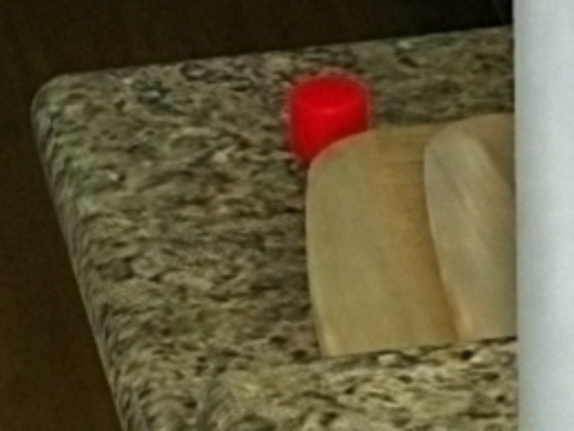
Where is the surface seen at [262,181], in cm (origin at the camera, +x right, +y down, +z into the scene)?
(-1.0, -1.3, 200.1)

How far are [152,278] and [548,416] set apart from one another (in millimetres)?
486

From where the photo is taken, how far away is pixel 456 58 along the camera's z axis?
2094 millimetres

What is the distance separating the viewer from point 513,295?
1.839 metres

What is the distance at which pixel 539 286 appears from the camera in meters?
1.449

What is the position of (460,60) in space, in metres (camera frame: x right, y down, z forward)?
(0.071, -0.064, 2.092)

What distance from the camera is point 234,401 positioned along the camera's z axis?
5.292 ft

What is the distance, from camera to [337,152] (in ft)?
6.506

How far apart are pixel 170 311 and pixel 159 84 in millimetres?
196

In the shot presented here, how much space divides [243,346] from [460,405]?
0.939ft

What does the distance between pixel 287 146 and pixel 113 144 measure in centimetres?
7.0

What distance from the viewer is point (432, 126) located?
200.1 centimetres

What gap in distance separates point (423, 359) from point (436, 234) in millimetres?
260

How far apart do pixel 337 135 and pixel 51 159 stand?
123 millimetres

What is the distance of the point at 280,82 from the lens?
81.87 inches

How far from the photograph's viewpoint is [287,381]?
1.622 metres

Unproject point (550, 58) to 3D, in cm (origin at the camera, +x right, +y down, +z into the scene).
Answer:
(7.3, -4.3, 140.7)

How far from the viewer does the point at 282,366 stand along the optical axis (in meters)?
1.631
